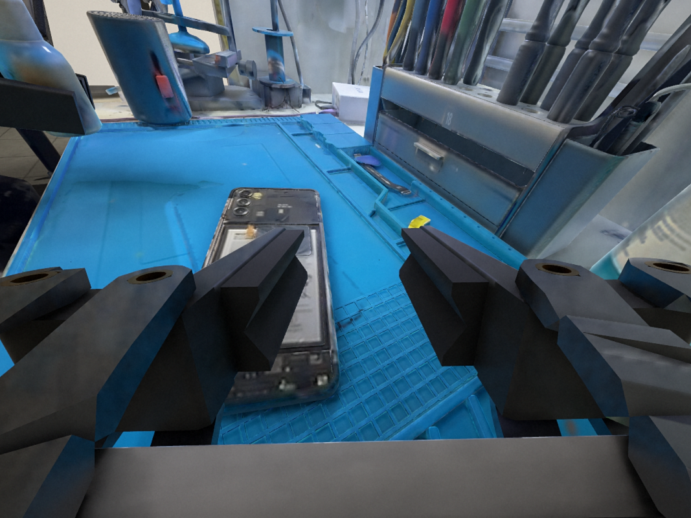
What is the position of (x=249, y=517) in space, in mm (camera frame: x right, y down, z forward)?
(-6, 17, 17)

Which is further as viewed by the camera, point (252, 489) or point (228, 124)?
point (228, 124)

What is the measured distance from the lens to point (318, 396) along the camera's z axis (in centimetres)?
10.5

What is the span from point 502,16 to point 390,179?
153 millimetres

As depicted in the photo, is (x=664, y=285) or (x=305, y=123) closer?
(x=664, y=285)

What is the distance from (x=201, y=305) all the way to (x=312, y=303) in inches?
3.63

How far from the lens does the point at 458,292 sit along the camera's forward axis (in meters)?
0.051

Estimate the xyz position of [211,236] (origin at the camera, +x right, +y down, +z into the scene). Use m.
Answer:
(-0.095, -0.016, 0.180)

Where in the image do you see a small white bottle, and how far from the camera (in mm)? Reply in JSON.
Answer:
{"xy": [39, 70], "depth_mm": 152}

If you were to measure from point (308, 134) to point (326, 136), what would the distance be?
0.043 m

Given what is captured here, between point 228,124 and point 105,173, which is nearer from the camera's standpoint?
point 105,173

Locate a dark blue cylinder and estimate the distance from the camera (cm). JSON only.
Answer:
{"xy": [162, 103], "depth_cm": 28.8}

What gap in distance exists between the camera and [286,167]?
266 millimetres

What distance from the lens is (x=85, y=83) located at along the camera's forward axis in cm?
18.8

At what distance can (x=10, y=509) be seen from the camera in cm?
1.3

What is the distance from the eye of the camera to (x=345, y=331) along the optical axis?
13.4 cm

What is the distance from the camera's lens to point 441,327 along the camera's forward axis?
0.200 feet

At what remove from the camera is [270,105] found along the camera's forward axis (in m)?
0.403

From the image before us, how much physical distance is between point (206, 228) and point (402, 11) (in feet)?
0.916
